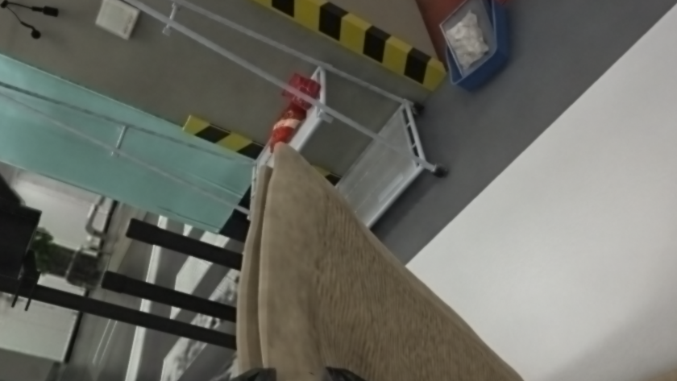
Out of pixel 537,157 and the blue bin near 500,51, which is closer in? pixel 537,157
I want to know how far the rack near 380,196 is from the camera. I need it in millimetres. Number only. 2079
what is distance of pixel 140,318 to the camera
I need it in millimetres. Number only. 1798
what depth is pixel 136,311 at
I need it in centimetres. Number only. 180.6
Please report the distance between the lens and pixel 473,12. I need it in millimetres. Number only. 1935
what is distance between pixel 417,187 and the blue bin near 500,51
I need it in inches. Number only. 20.9
